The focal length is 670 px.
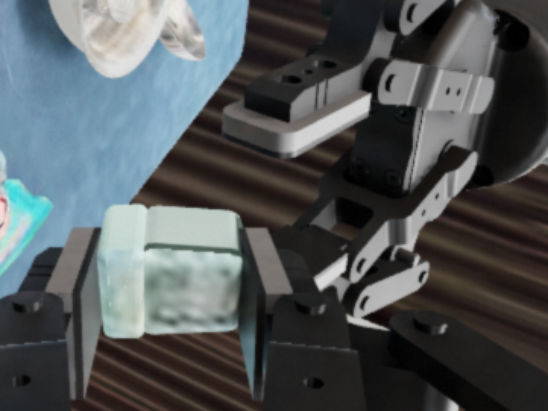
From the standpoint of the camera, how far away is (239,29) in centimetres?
79.8

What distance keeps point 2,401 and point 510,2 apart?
0.744 ft

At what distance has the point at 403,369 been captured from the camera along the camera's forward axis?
4.35 inches

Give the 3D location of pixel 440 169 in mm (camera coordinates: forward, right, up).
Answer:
(234, 55, 13)

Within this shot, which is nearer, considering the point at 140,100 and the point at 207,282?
the point at 207,282

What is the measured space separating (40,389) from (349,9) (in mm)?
137

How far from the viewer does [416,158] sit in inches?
8.83

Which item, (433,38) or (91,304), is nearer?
(91,304)

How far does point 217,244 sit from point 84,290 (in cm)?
3.4

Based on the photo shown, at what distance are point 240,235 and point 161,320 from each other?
0.086 ft

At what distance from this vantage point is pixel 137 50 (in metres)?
0.449

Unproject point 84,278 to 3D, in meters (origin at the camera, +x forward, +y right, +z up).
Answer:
(0.123, -0.036, -0.014)

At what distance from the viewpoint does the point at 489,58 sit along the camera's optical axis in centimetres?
24.4

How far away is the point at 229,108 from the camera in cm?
16.7

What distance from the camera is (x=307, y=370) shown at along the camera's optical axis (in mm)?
89

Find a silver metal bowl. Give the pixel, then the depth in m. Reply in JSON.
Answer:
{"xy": [105, 41], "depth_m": 0.441}

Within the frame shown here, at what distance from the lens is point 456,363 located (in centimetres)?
10.4
